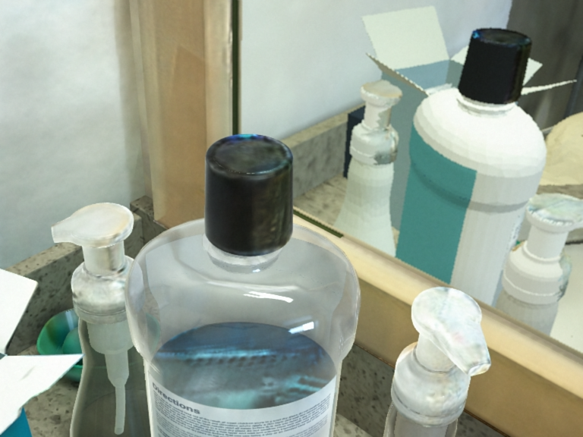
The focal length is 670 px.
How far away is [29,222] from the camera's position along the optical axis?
1.745ft

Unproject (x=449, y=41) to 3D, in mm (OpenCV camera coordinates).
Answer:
(82, -92, 350)

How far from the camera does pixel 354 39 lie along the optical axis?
15.33 inches

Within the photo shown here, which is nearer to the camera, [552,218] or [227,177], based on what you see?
[227,177]

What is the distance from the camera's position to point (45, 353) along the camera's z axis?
0.532m

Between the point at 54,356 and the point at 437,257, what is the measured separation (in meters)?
0.227

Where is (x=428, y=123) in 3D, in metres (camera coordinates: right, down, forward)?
(0.077, -0.054, 0.378)

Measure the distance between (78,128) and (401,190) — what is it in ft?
0.887

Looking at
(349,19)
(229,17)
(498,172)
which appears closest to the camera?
(498,172)

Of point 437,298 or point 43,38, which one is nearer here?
point 437,298

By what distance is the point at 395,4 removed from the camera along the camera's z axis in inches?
14.28

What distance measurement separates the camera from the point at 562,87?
320 millimetres

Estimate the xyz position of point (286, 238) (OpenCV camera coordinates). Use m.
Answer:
(-0.002, 0.009, 0.312)

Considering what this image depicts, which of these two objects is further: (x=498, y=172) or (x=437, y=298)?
(x=498, y=172)

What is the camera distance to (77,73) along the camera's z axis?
511 millimetres

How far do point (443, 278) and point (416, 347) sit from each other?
73 mm

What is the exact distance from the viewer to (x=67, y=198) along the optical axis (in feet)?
1.809

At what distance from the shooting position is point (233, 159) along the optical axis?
296 millimetres

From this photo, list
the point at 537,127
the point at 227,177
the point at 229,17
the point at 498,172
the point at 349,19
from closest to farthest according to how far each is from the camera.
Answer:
the point at 227,177, the point at 537,127, the point at 498,172, the point at 349,19, the point at 229,17

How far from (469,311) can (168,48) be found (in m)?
0.283

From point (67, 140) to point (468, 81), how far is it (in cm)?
32.2

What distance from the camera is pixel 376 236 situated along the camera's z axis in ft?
1.443

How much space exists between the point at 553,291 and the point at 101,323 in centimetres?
25.9
